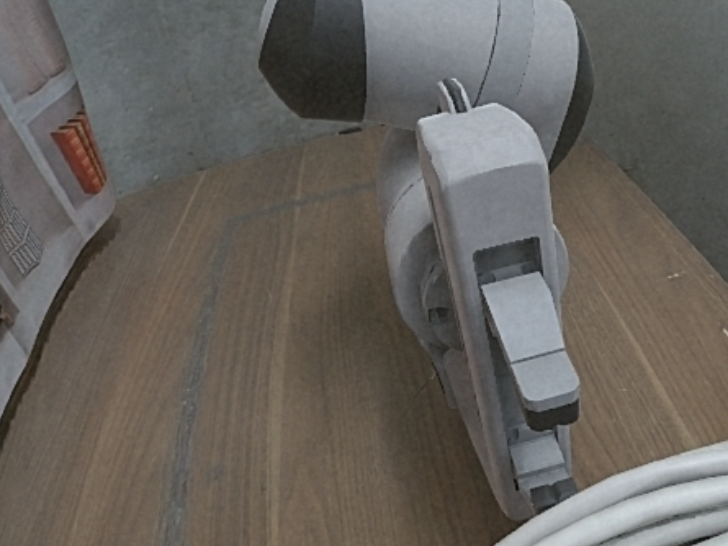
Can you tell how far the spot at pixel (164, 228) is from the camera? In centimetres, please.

83.5 centimetres.

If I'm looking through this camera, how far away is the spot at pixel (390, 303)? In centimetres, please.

55.6 centimetres.

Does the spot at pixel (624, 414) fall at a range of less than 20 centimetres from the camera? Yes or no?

No.

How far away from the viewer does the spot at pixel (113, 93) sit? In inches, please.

36.2 inches.

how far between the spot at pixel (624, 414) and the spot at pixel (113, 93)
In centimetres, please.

88.2 centimetres.

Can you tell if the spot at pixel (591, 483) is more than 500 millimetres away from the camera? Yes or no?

No.

